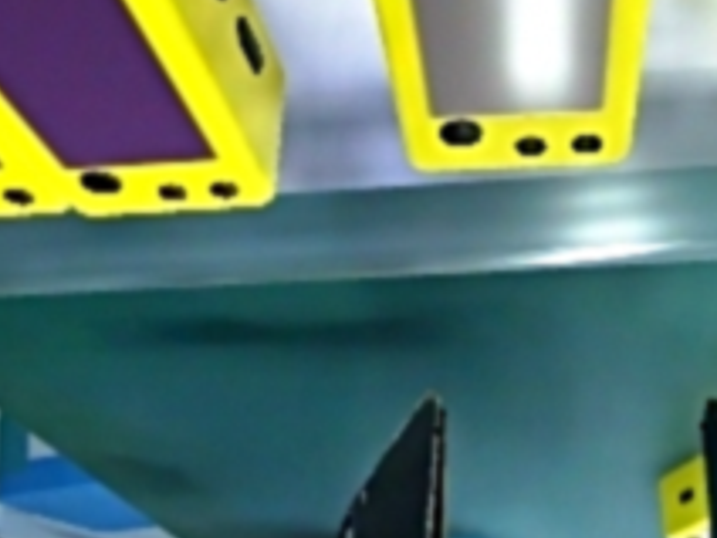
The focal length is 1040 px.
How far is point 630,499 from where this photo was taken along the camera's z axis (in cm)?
35.3

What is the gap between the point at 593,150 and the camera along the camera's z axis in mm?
114

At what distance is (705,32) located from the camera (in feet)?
0.408

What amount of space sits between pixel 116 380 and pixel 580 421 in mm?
120

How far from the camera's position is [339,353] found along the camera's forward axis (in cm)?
23.9

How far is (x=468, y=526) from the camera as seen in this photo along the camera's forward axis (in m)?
0.394

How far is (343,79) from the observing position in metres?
0.135

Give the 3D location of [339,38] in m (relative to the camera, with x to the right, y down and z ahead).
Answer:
(-0.002, -0.029, 0.131)

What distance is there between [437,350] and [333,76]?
4.37 inches

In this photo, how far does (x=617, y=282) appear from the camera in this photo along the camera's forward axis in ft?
0.656

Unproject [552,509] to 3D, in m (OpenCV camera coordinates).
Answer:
(0.070, 0.085, 0.368)

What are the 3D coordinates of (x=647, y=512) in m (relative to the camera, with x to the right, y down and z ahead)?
(0.105, 0.088, 0.370)

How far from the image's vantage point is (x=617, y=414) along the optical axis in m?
0.272

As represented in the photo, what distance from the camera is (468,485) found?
34.1 cm
